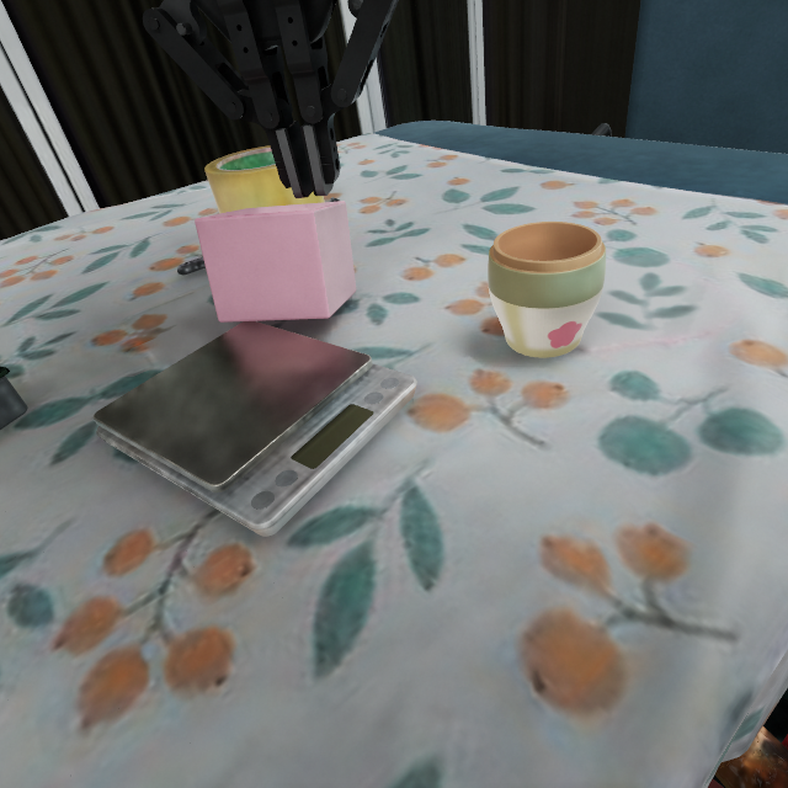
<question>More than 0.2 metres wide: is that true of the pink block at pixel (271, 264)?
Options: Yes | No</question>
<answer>No</answer>
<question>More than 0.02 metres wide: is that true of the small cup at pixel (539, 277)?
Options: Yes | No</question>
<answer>Yes</answer>
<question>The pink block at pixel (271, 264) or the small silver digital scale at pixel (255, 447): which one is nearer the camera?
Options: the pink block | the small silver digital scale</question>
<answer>the small silver digital scale</answer>
